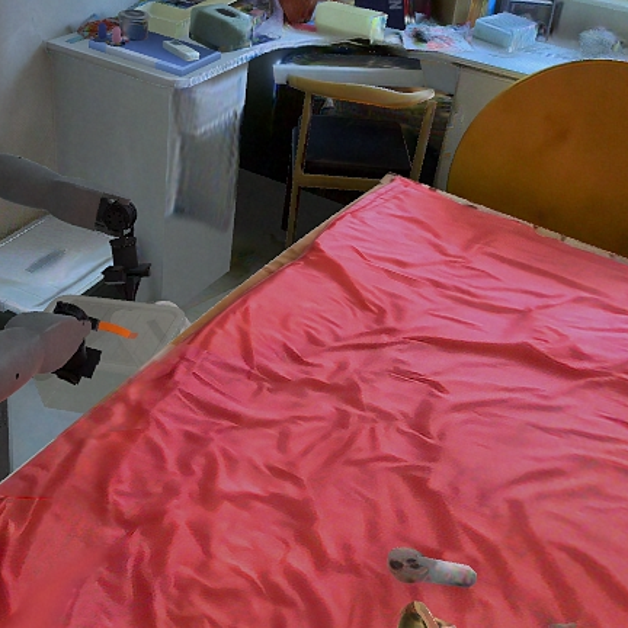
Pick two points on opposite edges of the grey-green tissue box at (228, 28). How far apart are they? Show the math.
Physical size ≈ 18.4 cm
Edges: (189, 26), (252, 30)
Size in pixels = √((252 − 189)² + (30 − 26)²) = 63 px
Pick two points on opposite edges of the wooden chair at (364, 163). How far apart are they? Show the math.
Physical size ≈ 41.2 cm
Edges: (289, 162), (421, 165)
Size in pixels = √((421 − 289)² + (165 − 162)²) = 132 px
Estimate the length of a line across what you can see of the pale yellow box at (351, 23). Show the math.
Physical size ≈ 21.1 cm
Edges: (315, 15), (385, 31)
Size in pixels = √((385 − 315)² + (31 − 15)²) = 72 px
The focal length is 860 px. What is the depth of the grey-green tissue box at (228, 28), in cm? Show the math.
Distance = focal length × physical size / size in pixels = 860 × 18.4 / 63 = 251.2 cm
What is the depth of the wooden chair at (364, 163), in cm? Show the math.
Distance = focal length × physical size / size in pixels = 860 × 41.2 / 132 = 268.4 cm
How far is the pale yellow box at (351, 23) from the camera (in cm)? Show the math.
Distance = focal length × physical size / size in pixels = 860 × 21.1 / 72 = 252.0 cm
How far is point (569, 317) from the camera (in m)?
1.896
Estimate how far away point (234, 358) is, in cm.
169.4
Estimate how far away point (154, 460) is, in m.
1.447
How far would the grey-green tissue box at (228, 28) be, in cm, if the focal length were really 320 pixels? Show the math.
Distance = focal length × physical size / size in pixels = 320 × 18.4 / 63 = 93.5 cm
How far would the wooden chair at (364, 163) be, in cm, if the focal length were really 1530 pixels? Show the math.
Distance = focal length × physical size / size in pixels = 1530 × 41.2 / 132 = 477.5 cm
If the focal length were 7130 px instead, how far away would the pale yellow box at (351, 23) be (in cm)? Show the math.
Distance = focal length × physical size / size in pixels = 7130 × 21.1 / 72 = 2089.5 cm
